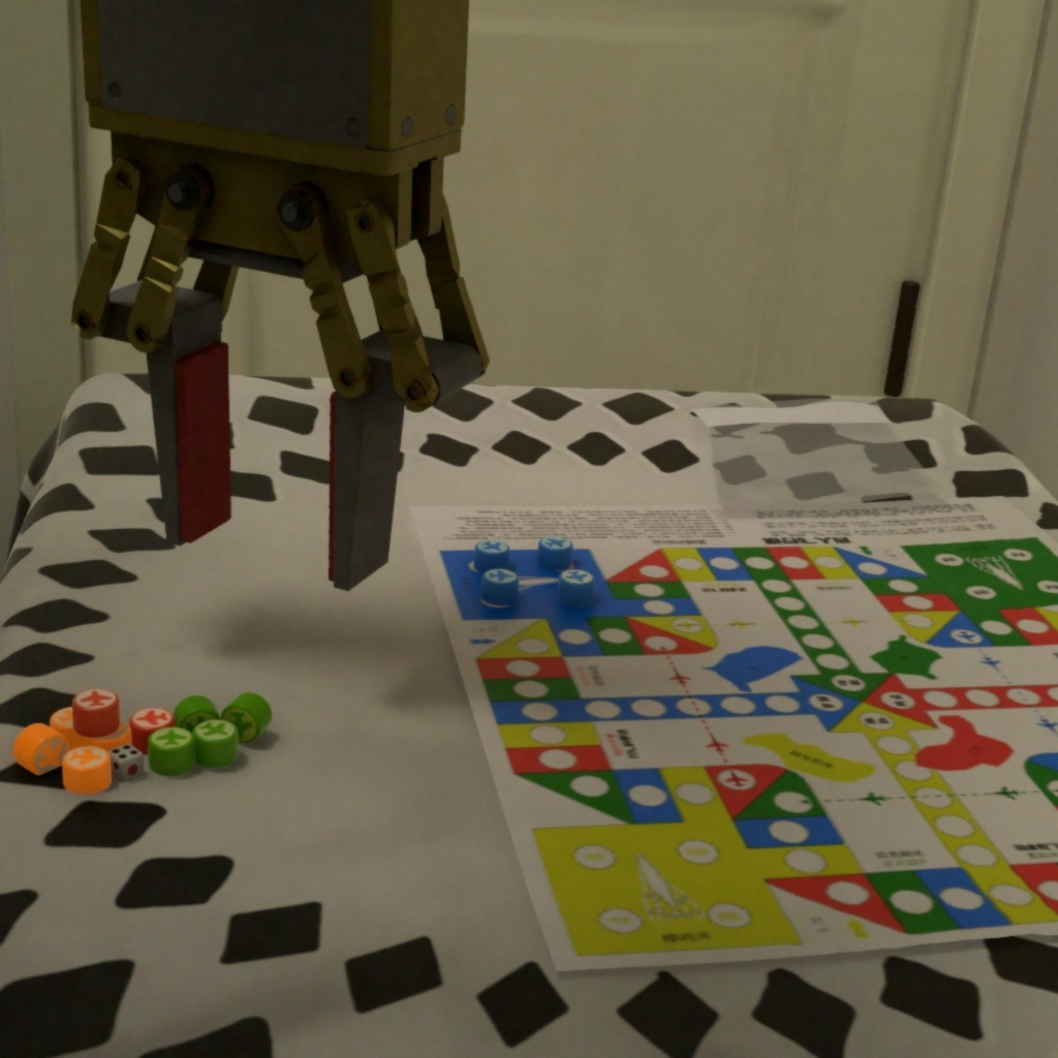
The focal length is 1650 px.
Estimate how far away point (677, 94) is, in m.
1.50
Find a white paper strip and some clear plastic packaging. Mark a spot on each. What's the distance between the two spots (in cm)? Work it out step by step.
White paper strip: pixel (843, 413), depth ≈ 72.1 cm
Clear plastic packaging: pixel (838, 473), depth ≈ 66.9 cm
Difference across the image ≈ 3.0 cm
Depth difference = 72.1 - 66.9 = 5.2 cm
Distance = √(difference across the image² + depth difference²) = √(3.0² + 5.2²) = 6.0 cm
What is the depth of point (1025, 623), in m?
0.56
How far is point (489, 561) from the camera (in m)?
0.56
